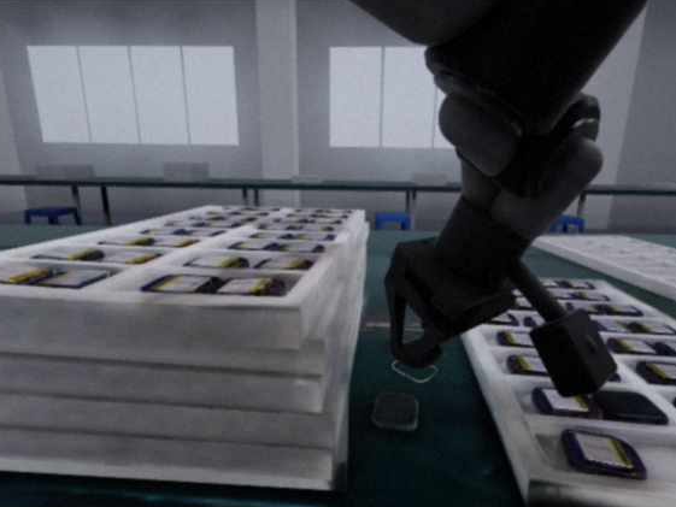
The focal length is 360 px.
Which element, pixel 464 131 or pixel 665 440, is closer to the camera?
pixel 464 131

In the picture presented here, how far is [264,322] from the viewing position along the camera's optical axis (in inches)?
8.08

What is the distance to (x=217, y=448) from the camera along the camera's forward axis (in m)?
0.23

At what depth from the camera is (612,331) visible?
423 mm

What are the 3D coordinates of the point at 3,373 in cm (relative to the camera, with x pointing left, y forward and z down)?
(21.5, 24.5, 7.8)

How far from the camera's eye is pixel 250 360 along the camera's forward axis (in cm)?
22.6

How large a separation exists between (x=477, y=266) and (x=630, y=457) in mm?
175

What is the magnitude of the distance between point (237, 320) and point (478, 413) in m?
0.24

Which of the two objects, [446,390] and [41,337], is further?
[446,390]

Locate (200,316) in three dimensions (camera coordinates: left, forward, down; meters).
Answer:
(0.077, 0.209, 0.035)

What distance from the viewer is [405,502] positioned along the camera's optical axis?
0.778 feet

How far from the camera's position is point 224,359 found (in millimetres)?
229

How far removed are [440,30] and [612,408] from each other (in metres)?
0.32

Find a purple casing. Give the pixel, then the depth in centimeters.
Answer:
[606,449], 24.5 centimeters

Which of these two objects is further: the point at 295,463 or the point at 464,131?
the point at 295,463

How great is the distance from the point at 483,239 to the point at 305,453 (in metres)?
0.17

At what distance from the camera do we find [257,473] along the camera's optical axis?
232 mm

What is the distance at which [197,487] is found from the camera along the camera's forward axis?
0.25 meters
